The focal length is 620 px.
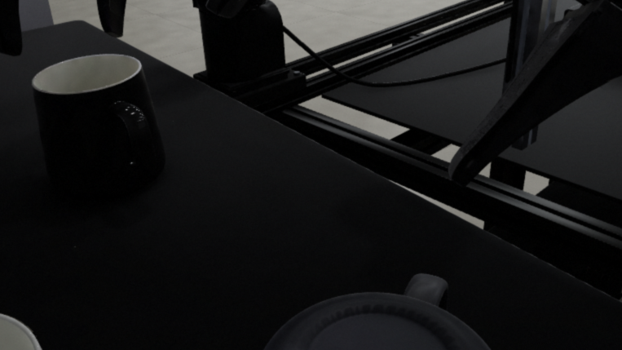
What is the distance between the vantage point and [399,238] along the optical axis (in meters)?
0.42

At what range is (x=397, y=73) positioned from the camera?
0.86 meters

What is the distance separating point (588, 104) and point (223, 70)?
0.43 m

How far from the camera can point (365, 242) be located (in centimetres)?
42.1

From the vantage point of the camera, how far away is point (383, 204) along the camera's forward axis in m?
0.46

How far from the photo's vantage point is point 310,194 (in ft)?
1.57

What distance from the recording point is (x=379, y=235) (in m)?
0.43

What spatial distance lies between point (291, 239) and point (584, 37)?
26.7cm

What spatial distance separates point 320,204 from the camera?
46.5 centimetres

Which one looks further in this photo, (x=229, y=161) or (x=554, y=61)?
(x=229, y=161)

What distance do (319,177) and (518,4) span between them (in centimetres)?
25.5

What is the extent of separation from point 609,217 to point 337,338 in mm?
866

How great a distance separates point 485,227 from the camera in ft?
3.44

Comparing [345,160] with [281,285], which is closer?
[281,285]

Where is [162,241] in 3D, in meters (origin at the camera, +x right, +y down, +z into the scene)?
(-0.103, 0.046, 0.430)

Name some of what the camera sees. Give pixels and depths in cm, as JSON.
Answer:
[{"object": "black wires", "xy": [452, 73], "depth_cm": 84.1}, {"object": "black cup", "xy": [111, 100], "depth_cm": 44.7}]

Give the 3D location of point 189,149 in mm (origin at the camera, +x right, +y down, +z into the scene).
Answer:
(-108, -22, 550)

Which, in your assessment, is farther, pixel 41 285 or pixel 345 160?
pixel 345 160
